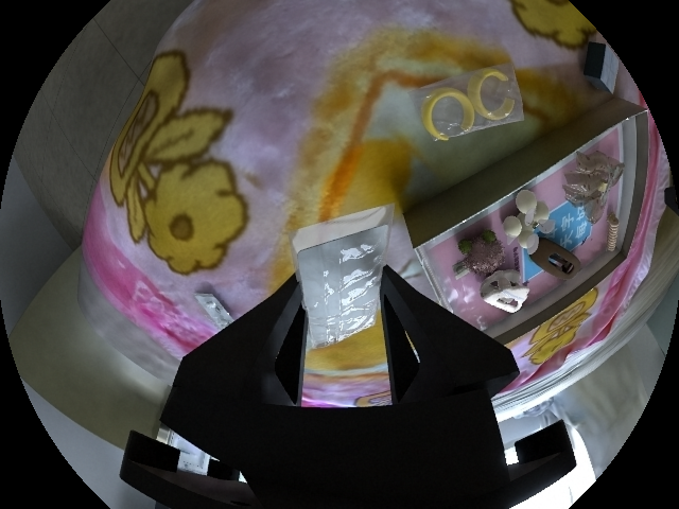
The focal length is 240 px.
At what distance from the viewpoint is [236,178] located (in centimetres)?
15.7

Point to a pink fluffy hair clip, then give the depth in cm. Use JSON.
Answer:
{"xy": [480, 262], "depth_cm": 17.5}

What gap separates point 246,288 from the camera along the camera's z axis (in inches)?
9.29

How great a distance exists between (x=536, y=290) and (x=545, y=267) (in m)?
0.066

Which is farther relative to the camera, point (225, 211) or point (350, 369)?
point (350, 369)

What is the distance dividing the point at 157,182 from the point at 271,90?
126mm

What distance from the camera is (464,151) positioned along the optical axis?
14.5cm

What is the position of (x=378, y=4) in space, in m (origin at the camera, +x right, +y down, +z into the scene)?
(0.023, -0.147, 0.081)

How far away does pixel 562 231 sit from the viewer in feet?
0.592

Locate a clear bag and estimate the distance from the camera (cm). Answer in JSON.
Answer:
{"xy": [329, 281], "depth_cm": 9.3}

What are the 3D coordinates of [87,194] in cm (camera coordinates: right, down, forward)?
(-137.6, -32.7, 72.3)

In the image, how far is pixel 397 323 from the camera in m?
0.099

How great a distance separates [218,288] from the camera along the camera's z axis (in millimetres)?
237

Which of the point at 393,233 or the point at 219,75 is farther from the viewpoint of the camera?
the point at 393,233

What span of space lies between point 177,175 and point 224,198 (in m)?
0.047

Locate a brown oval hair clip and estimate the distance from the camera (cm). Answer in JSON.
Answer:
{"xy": [561, 274], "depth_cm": 19.0}

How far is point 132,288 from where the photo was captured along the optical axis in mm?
243

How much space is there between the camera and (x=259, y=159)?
15.1cm

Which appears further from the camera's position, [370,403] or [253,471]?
[370,403]

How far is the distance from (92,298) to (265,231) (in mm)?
488
